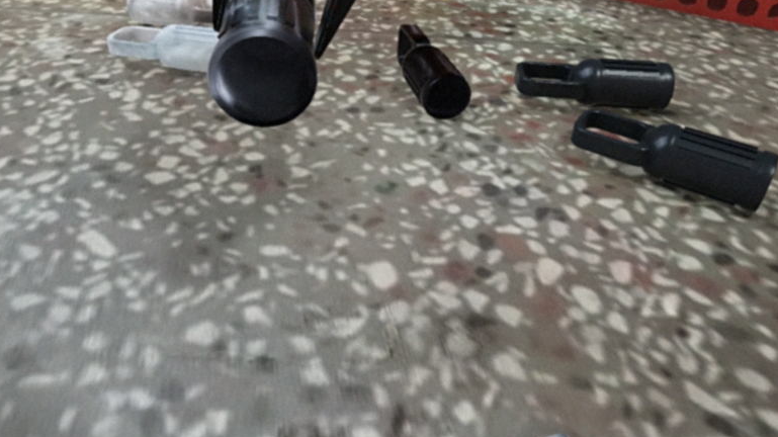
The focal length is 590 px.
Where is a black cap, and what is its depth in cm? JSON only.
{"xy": [278, 67], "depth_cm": 18.1}
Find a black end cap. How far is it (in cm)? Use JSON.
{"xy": [721, 165], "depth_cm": 25.6}
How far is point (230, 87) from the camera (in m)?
0.16
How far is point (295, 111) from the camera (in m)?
0.15
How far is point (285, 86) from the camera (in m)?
0.17
